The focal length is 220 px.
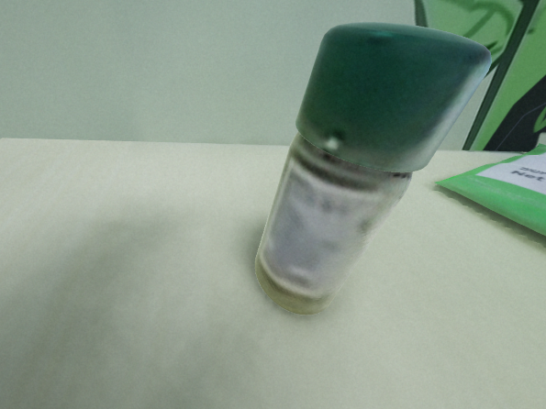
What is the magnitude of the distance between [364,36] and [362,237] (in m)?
0.050

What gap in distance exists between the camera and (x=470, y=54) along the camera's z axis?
4.6 cm

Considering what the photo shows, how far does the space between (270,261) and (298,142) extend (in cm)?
4.6

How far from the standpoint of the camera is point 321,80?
58 millimetres

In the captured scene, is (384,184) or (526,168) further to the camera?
(526,168)

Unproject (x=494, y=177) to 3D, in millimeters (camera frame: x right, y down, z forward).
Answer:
(163, -20, 186)

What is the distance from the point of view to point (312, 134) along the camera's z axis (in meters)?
0.062

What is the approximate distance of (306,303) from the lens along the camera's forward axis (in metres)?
0.087

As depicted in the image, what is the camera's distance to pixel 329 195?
2.52 inches

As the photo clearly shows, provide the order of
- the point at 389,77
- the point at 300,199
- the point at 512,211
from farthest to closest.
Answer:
the point at 512,211 > the point at 300,199 > the point at 389,77

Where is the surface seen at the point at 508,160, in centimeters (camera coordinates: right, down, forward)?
(20.1, -3.7, 21.7)

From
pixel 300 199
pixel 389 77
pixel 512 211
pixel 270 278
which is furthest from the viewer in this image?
pixel 512 211

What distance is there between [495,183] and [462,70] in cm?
18.4

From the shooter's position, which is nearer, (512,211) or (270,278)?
(270,278)

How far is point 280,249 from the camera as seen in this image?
0.082 metres

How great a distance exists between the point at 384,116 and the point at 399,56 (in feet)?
0.037

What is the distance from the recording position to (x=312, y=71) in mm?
63

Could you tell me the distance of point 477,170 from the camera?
195mm

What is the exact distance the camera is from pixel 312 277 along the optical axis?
80 mm

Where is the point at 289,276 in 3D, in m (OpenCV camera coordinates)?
(0.006, 0.026, 0.083)

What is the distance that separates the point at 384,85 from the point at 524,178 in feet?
0.671
